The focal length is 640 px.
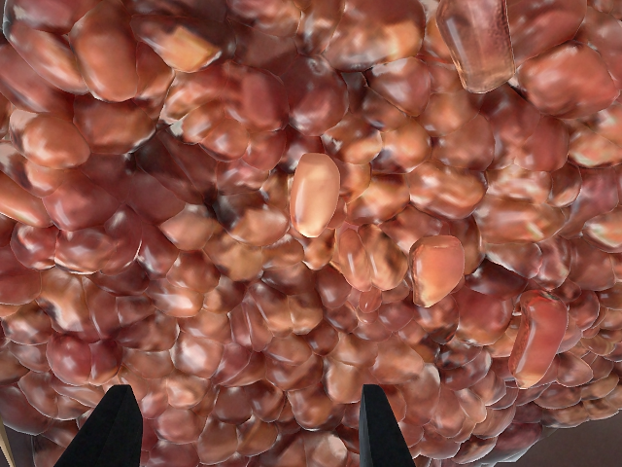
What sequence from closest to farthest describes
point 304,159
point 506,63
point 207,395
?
point 506,63, point 304,159, point 207,395

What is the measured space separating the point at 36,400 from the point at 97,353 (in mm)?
50

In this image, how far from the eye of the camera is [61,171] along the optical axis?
0.22 m

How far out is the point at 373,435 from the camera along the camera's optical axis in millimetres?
101

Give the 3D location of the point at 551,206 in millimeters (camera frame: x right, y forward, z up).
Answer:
(93, 249, 10)

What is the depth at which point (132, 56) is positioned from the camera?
0.682 ft

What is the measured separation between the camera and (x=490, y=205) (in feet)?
0.85

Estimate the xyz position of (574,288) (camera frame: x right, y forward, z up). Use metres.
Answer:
(0.113, 0.276, -0.024)

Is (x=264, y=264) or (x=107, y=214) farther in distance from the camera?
(x=264, y=264)

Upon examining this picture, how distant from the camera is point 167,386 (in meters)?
0.27

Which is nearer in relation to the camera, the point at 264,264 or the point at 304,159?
the point at 304,159

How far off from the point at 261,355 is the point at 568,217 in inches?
5.54

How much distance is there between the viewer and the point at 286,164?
0.842 ft

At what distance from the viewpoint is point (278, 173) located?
25.8cm

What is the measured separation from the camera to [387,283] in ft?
0.85

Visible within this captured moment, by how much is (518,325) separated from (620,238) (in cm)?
5.8
